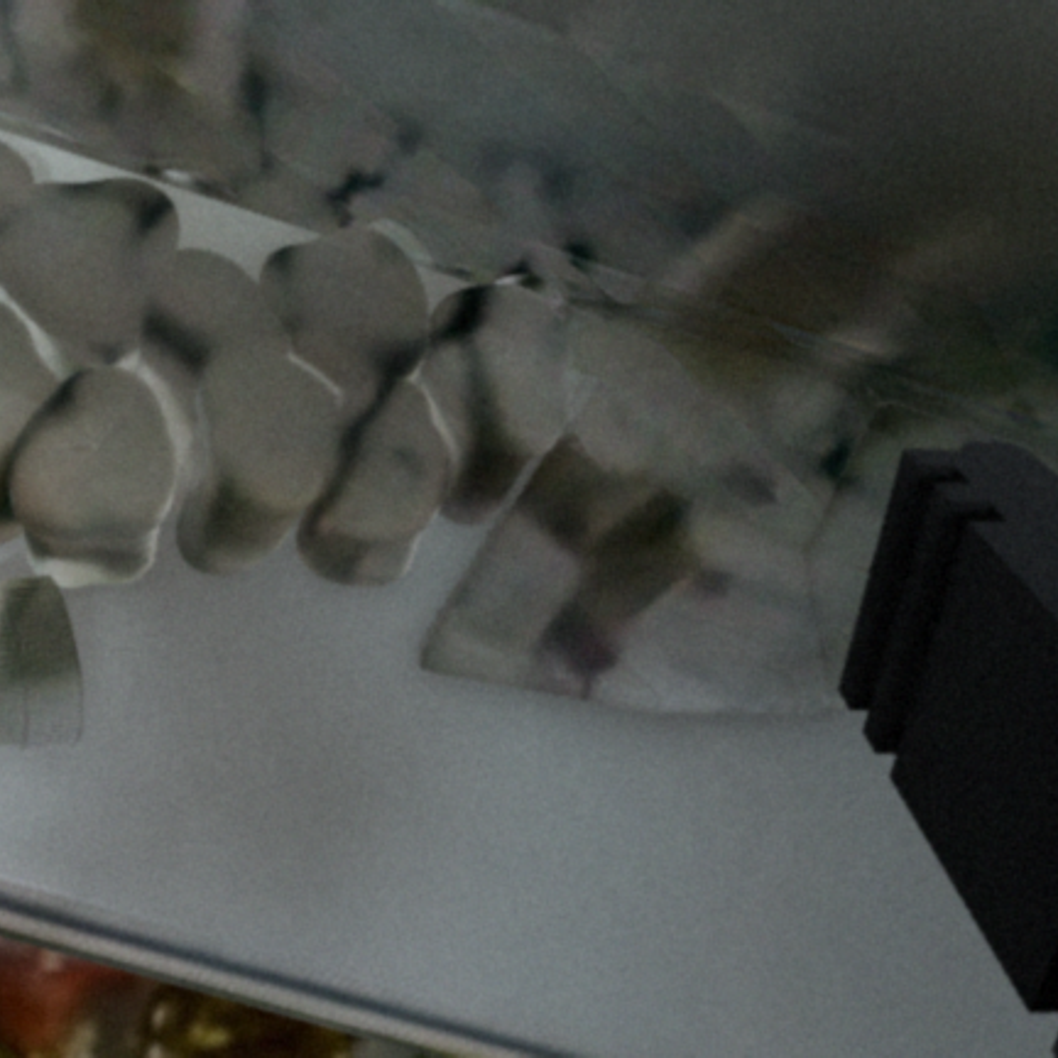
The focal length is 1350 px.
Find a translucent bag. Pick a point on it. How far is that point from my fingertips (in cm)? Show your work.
Where the fingertips would meet: at (250, 559), depth ≈ 7.4 cm
Translucent bag: at (552, 613), depth ≈ 46.6 cm
Forward = object depth - fingertip depth = 46.6 - 7.4 = 39.2 cm
Right of the fingertips ≈ 6.8 cm
Down from the fingertips ≈ 2.8 cm
Straight-line distance = sqrt(forward^2 + right^2 + down^2) = sqrt(39.2^2 + 6.8^2 + 2.8^2) = 39.9 cm
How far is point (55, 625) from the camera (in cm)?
39.2
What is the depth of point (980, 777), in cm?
6.4
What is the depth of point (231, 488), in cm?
40.3
